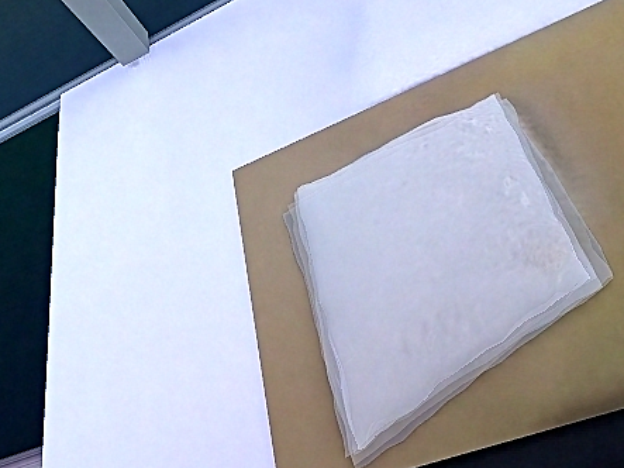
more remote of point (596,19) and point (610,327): point (596,19)
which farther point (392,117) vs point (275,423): point (392,117)
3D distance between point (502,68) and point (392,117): 9 centimetres
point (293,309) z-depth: 31 centimetres
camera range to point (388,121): 35 centimetres
